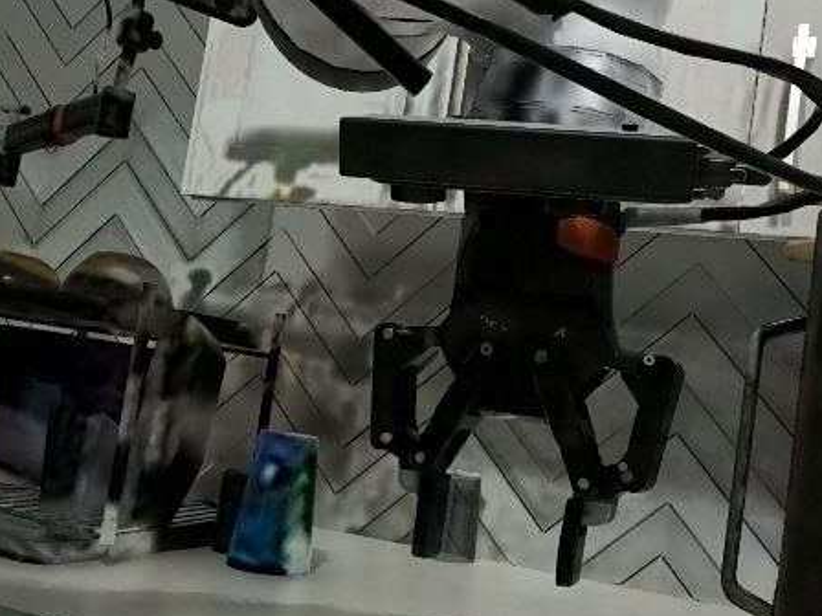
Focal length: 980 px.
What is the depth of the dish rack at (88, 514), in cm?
88.0
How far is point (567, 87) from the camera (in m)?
0.406
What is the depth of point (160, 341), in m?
0.951
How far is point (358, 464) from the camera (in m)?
1.326
